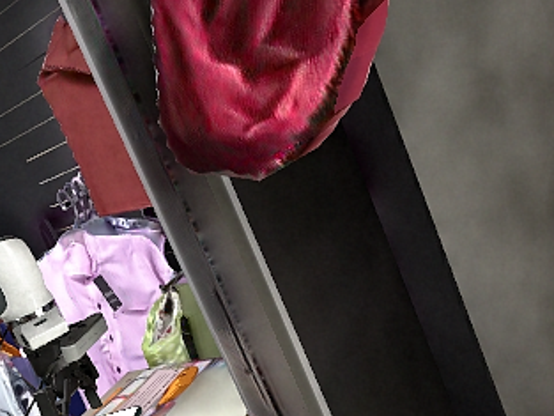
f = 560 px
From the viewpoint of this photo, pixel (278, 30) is 23.2 inches away.
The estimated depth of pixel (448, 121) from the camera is 56.4 inches.
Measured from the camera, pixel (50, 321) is 33.5 inches away.
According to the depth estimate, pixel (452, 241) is 60.1 inches from the camera.
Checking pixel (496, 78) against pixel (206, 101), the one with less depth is pixel (206, 101).
